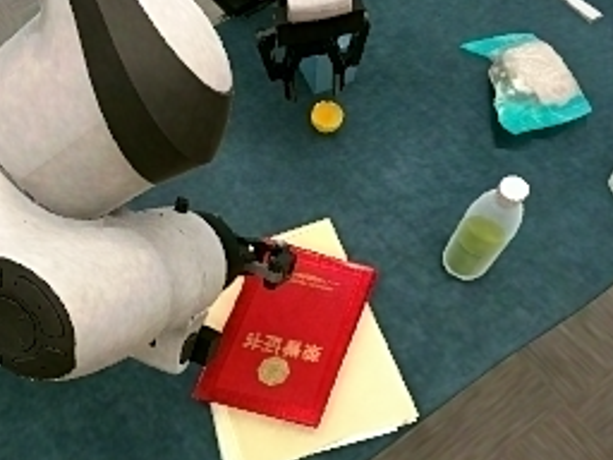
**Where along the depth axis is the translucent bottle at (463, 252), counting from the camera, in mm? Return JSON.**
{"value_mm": 656}

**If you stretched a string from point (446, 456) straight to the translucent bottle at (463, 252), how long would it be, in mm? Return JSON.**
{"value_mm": 841}

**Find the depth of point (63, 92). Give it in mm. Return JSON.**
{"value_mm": 245}

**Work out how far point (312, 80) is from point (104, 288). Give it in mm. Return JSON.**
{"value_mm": 664}

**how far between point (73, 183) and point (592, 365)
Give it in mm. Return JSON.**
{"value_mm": 1525}

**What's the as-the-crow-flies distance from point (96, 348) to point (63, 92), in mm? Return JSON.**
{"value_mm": 121}

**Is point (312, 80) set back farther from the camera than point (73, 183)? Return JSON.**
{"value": true}

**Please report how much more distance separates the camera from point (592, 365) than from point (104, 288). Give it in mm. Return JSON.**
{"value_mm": 1165}

